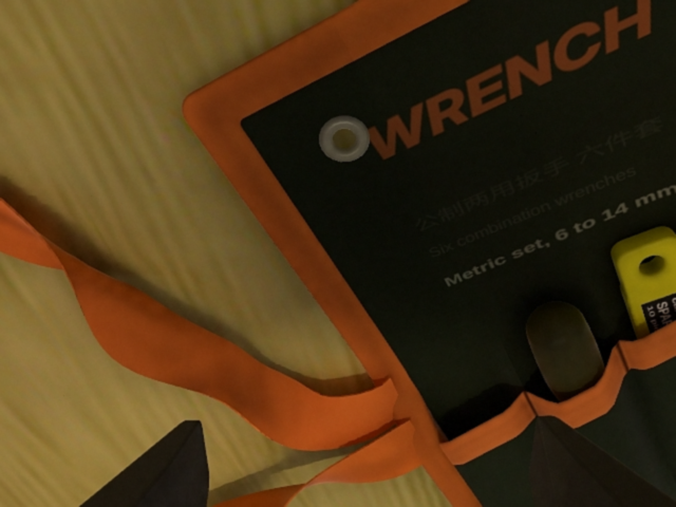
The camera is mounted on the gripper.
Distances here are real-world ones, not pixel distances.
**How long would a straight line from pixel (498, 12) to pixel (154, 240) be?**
Around 9.6 centimetres

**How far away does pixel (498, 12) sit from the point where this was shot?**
Around 12.9 centimetres

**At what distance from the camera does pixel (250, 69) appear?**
Around 13.6 centimetres

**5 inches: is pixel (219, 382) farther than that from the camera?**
Yep

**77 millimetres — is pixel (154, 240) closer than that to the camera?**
Nope

